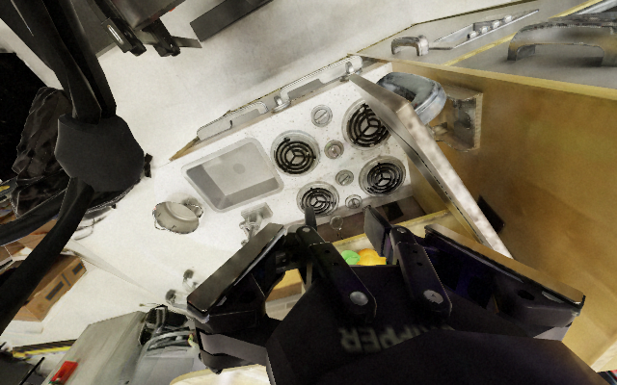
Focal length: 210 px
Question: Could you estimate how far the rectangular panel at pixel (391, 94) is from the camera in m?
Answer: about 0.133 m

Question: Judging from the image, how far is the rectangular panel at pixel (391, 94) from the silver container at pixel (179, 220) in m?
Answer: about 0.741 m

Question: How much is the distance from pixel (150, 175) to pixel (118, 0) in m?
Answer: about 1.169 m

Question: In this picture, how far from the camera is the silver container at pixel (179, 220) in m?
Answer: about 0.684 m

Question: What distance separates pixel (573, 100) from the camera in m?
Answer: about 0.148 m

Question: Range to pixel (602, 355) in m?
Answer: about 0.196 m

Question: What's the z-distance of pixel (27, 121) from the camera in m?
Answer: about 0.831 m

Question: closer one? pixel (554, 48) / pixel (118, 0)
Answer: pixel (554, 48)

